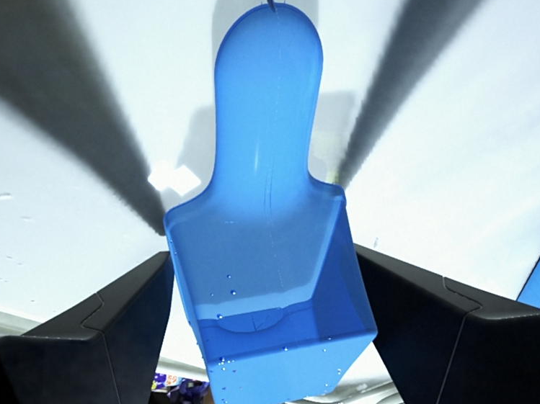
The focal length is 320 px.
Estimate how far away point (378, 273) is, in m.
0.09
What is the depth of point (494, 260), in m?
0.18
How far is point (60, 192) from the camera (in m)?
0.09
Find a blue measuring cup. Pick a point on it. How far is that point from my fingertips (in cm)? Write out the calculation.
Where the fingertips would meet: at (253, 262), depth ≈ 11.2 cm
Blue measuring cup: at (248, 333), depth ≈ 7.9 cm
Forward = object depth - fingertip depth = 7.9 - 11.2 = -3.3 cm
Right of the fingertips ≈ -0.3 cm
Down from the fingertips ≈ 1.4 cm
Total distance = √(forward² + right² + down²) = √((-3.3)² + (-0.3)² + 1.4²) = 3.6 cm
